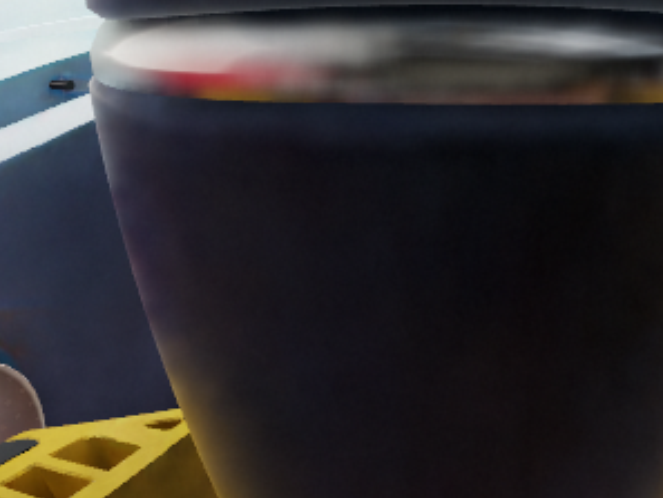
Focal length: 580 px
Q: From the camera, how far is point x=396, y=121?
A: approx. 2.3 cm
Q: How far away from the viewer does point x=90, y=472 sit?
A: approx. 7.1 cm
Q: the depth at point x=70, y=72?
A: approx. 22.5 cm
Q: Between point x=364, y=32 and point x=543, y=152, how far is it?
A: approx. 0.9 cm
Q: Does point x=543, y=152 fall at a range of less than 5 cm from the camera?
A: yes
